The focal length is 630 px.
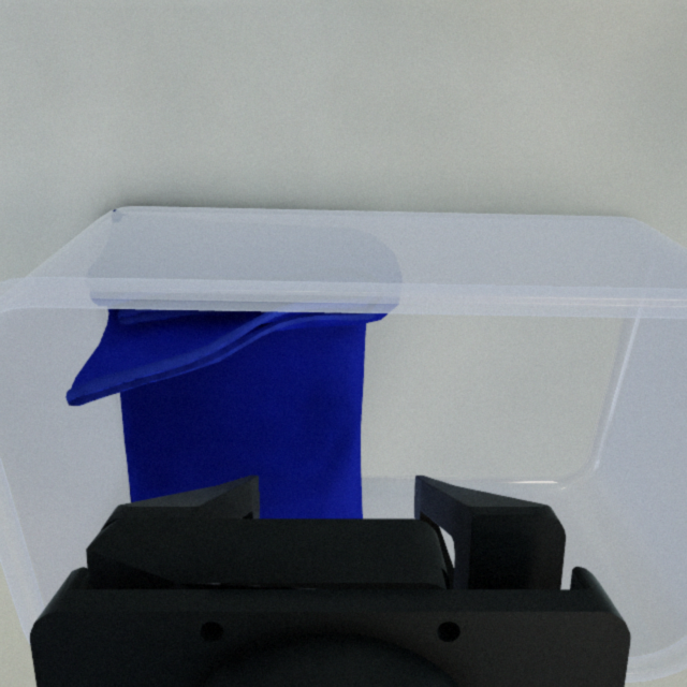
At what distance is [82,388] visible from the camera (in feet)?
0.586

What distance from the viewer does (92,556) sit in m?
0.124

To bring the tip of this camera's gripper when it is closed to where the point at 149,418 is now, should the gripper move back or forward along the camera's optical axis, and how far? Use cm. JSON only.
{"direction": "forward", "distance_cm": 3.3}

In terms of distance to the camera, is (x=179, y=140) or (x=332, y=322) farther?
(x=179, y=140)

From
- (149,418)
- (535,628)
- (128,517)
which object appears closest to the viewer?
(535,628)

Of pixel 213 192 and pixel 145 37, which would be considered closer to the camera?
pixel 145 37

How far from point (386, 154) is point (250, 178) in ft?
0.168

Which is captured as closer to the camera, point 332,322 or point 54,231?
point 332,322

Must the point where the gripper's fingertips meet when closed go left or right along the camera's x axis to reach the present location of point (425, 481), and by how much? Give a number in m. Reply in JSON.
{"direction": "right", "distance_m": 0.027}

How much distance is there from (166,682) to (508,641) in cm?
5.9

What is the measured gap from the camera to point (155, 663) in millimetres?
109

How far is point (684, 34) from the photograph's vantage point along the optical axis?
214mm

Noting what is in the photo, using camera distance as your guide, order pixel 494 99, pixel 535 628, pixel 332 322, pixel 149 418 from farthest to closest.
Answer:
pixel 149 418 → pixel 494 99 → pixel 332 322 → pixel 535 628

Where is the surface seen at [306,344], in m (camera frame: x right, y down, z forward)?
(-0.014, 0.000, 0.236)

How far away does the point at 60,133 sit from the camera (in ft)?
0.741

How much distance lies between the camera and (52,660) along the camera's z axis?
108 millimetres

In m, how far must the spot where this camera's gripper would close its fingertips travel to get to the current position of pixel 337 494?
0.045

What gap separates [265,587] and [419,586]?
0.093ft

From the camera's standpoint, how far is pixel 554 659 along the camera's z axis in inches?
4.26

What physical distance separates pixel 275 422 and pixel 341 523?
0.117 m

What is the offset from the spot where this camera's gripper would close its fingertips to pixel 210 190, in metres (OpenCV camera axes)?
(-0.047, -0.108, 0.024)

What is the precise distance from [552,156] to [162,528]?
0.614 feet

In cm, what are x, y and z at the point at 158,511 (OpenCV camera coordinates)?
(-3.9, 3.6, 13.5)

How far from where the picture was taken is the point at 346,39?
21.3cm

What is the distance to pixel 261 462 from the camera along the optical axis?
253 millimetres

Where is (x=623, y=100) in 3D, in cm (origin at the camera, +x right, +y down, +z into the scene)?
(9.9, -8.6, 22.4)

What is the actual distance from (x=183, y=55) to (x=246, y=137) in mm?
33
